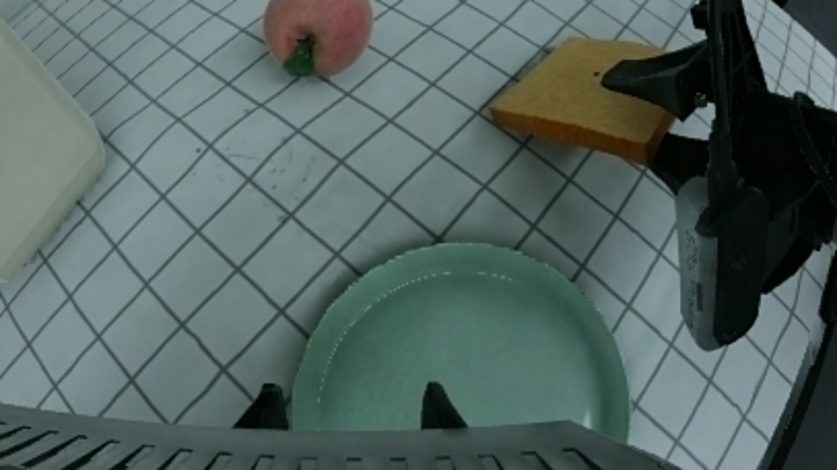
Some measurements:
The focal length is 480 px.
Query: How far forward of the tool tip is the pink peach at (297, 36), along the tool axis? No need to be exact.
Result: about 20 cm
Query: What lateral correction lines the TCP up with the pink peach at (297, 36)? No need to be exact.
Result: left: 4 cm
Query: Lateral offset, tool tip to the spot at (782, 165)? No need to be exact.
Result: right: 17 cm
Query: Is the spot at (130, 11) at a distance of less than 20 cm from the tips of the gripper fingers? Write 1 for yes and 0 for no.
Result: 0
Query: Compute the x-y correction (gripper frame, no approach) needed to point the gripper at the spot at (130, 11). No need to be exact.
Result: left: 22 cm, then up: 17 cm
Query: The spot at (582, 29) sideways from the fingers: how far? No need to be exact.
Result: right: 19 cm
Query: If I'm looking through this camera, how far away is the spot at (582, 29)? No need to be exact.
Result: about 34 cm
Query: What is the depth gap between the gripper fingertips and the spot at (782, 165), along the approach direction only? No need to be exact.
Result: about 2 cm
